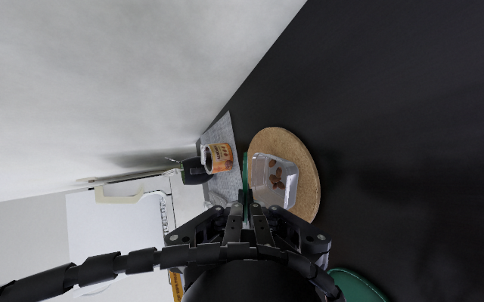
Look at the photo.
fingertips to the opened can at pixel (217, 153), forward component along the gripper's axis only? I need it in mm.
216
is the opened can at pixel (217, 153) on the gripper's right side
No.
